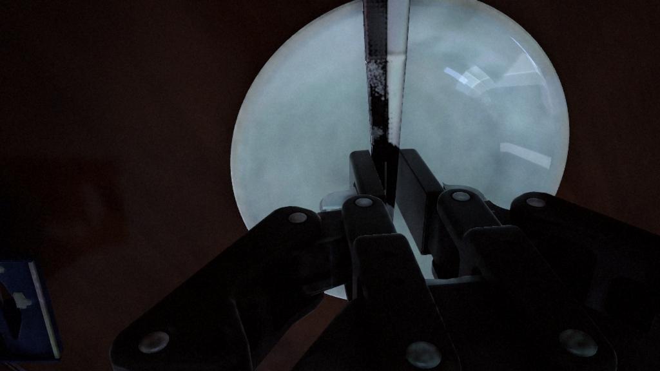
Which of point 123,25 and point 402,15 is at the greater distance from the camera?
(A) point 402,15 (B) point 123,25
Answer: B
Which of point 434,223 and point 375,283 is at the greater distance from the camera?
(A) point 375,283 (B) point 434,223
Answer: B
Which of point 6,155 and point 205,291 is at the greater distance from the camera?
(A) point 205,291 (B) point 6,155
Answer: B
Is point 173,359 out past 7.7 inches from the camera?
(A) Yes (B) No
Answer: B
what is distance between point 205,291 and point 6,155
(A) 2.9 inches (B) 4.5 inches (C) 6.8 inches (D) 1.9 inches
Answer: C
